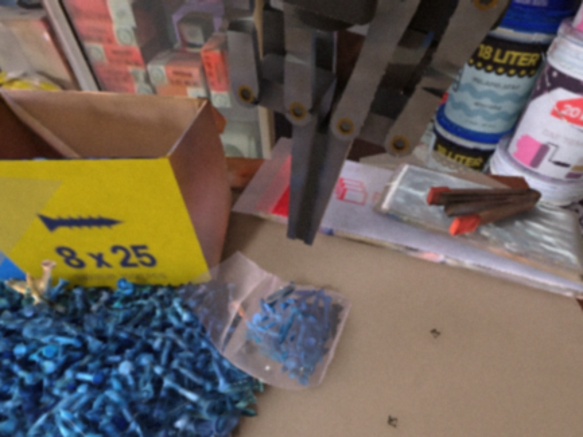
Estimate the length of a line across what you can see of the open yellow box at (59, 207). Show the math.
Physical size ~ 13.1 cm
Edges: (59, 91), (59, 278)
Size in pixels = 278 - 91 = 187 px
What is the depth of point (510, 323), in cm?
23.0
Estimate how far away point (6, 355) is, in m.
0.187
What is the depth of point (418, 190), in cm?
30.2
